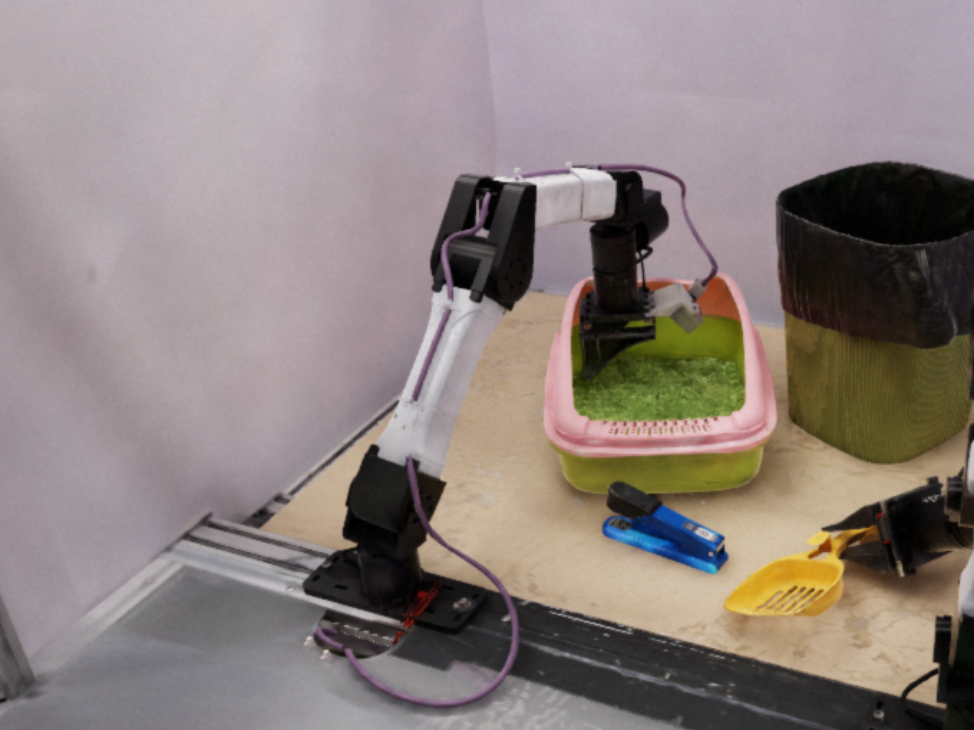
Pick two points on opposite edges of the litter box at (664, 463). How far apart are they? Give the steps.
Physical size ~ 23.8 cm
Edge pixels: (562, 468), (761, 459)
Size in the image = sqrt((761 - 562)**2 + (468 - 459)**2) = 199 px
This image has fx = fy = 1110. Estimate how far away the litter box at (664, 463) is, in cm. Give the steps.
Distance = focal length * physical size / size in the image = 1110 * 23.8 / 199 = 132.8 cm
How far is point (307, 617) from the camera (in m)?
1.169
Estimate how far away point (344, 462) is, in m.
1.438
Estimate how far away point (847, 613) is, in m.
1.150
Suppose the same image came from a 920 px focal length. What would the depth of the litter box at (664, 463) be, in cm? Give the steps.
Distance = focal length * physical size / size in the image = 920 * 23.8 / 199 = 110.0 cm
